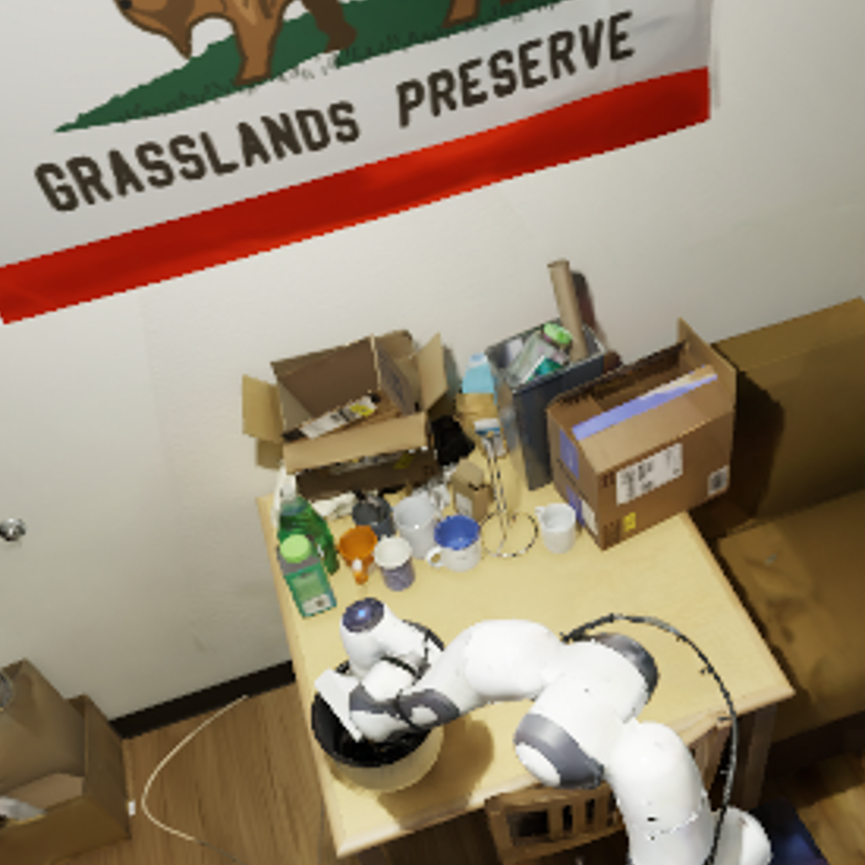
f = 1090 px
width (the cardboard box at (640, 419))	0.46 m
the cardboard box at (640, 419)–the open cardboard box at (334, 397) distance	0.66 m
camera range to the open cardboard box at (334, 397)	2.36 m
